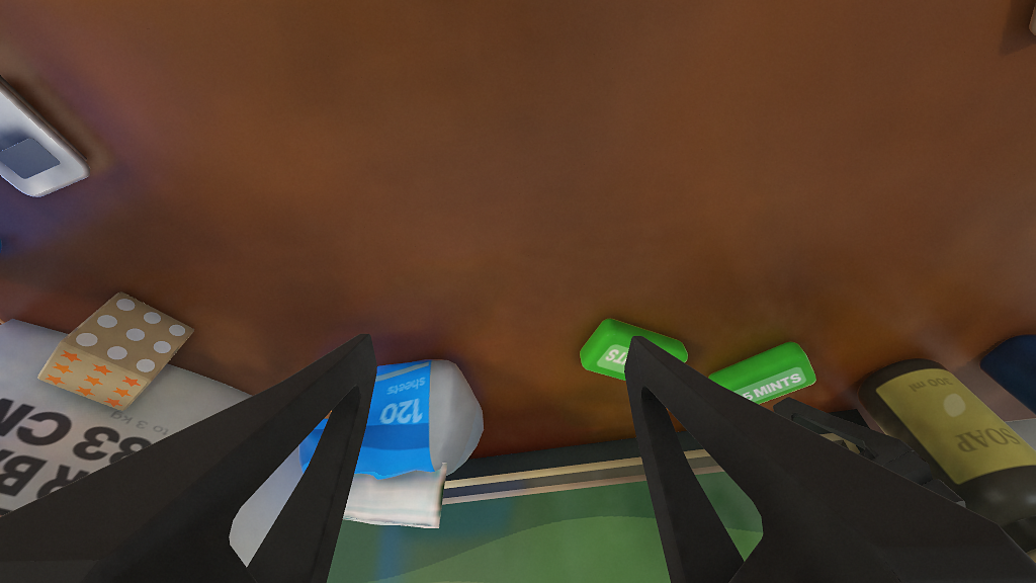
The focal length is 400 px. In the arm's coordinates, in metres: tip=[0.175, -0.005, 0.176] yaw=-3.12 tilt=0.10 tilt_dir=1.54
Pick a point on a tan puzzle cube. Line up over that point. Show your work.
Tan puzzle cube: at (112, 356)
Where the gripper would land: (504, 155)
Offset right in the picture ≈ -0.265 m
Offset up in the picture ≈ -0.127 m
Picture right, in the arm's axes = (cos(yaw), sin(yaw)) = (cos(-3.12), sin(-3.12)) = (-1.000, -0.022)
Picture up, in the arm's axes = (-sin(yaw), cos(yaw)) = (0.022, -1.000)
Move = offset right · picture right + offset up · picture up = -0.265 · (-1.000, -0.022) + (-0.127) · (0.022, -1.000) = (0.262, 0.133) m
Target = tip + move = (0.175, -0.005) + (0.262, 0.133) = (0.437, 0.128) m
Length of the move = √(0.262² + 0.133²) = 0.294 m
Already lined up (within 0.02 m)? 0.294 ≥ 0.02, so no
